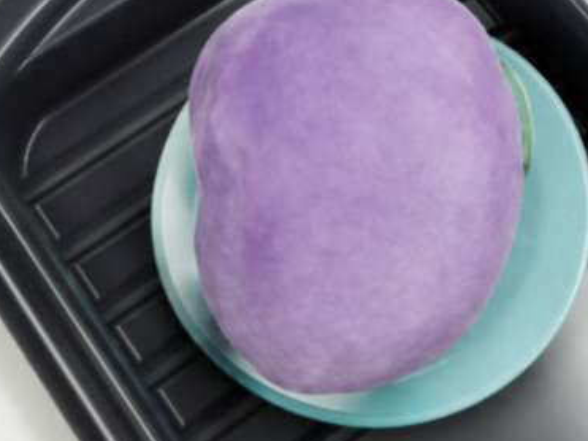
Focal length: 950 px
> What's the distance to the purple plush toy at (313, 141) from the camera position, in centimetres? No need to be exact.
16 cm
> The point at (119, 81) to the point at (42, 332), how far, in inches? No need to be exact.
3 in
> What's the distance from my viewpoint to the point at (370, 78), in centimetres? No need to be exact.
16 cm
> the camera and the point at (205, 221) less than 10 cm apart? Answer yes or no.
no
